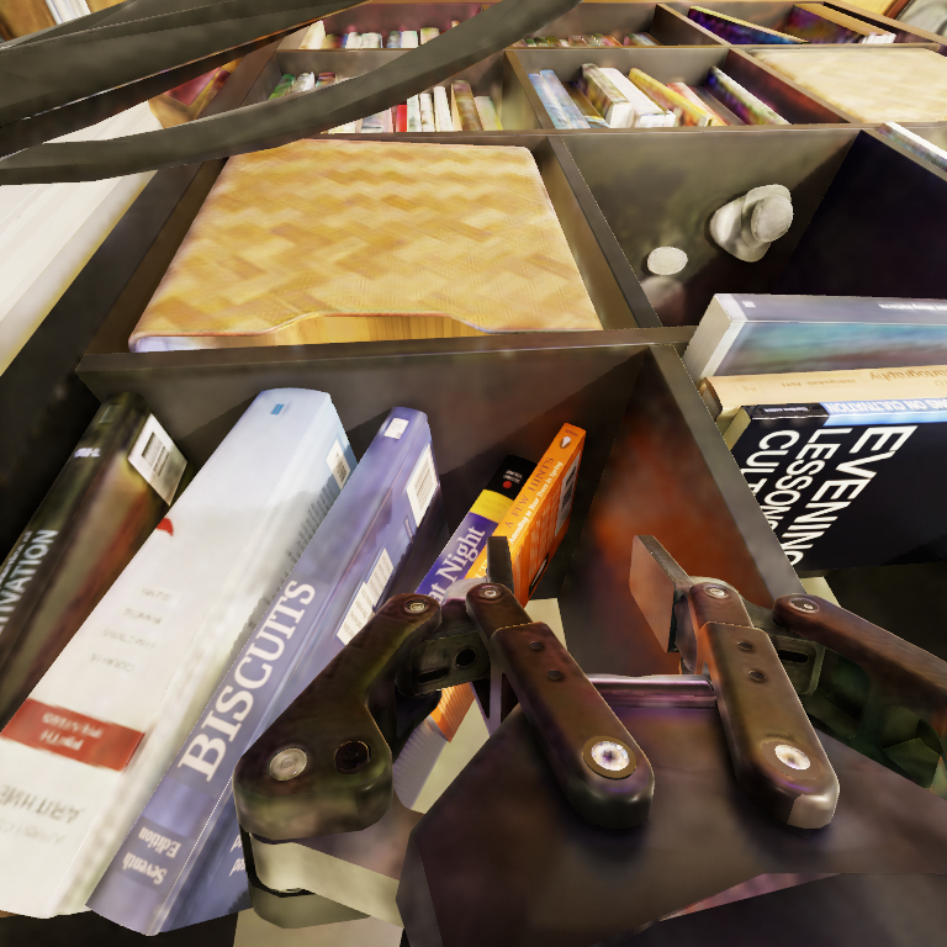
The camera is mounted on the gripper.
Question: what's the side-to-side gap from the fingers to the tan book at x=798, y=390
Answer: 0.151 m to the right

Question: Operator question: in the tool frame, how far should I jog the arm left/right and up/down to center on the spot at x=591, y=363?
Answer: 0.038 m to the right, 0.061 m up

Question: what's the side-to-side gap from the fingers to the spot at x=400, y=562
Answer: 0.084 m to the left

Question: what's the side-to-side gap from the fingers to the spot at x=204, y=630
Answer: 0.151 m to the left

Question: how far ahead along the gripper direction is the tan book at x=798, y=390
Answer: 0.122 m

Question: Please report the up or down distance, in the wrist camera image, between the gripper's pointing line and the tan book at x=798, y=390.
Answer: 0.048 m up

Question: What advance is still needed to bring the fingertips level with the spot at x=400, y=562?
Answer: 0.136 m

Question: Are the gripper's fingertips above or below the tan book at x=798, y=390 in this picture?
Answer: below

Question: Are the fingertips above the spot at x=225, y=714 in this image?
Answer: yes

